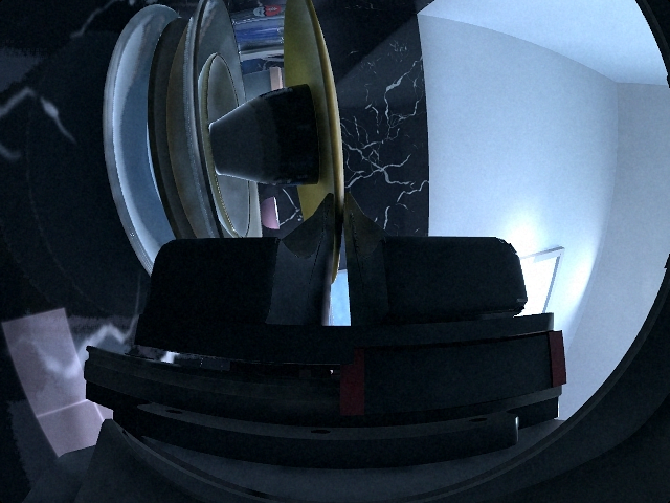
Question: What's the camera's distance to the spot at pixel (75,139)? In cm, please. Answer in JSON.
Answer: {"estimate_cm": 8.7}

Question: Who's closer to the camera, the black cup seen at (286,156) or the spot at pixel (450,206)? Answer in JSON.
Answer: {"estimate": "black cup seen at (286,156)"}

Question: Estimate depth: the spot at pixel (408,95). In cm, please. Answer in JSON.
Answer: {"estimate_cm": 84.7}

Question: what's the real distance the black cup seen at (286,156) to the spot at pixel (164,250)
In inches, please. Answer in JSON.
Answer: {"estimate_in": 6.0}

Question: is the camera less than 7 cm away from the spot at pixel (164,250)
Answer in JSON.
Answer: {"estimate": true}

